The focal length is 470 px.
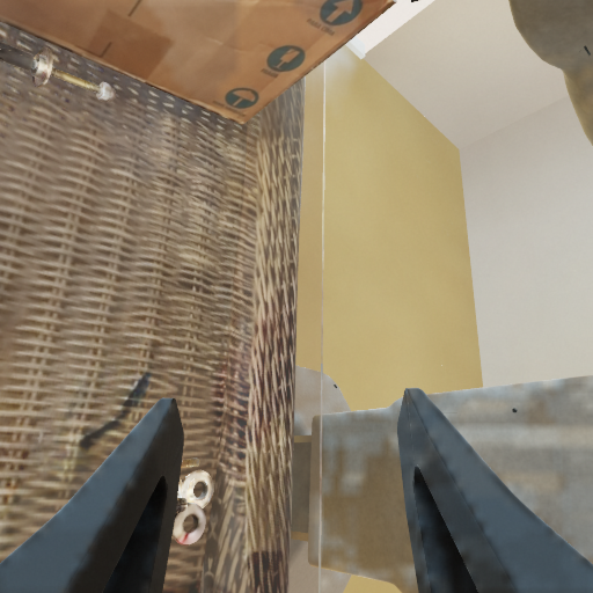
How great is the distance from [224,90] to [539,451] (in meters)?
0.39

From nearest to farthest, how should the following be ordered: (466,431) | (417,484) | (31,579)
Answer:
(31,579), (417,484), (466,431)

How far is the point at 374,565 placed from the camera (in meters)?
0.46

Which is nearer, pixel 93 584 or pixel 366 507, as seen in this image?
pixel 93 584

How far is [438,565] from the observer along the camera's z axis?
82 millimetres

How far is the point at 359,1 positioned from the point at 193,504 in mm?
342

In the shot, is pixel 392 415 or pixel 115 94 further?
pixel 392 415

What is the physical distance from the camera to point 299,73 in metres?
0.37

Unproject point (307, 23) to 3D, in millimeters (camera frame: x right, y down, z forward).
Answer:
(7, -185, 318)

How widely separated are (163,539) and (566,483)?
1.209ft

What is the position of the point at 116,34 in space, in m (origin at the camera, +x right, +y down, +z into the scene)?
(-0.119, -0.174, 0.311)

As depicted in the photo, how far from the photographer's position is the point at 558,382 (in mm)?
385

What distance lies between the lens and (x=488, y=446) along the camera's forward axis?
410 millimetres

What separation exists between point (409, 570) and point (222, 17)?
1.558 ft

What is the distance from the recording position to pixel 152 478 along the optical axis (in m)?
0.08

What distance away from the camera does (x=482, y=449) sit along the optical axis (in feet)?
1.36

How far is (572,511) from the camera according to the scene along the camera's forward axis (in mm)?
351
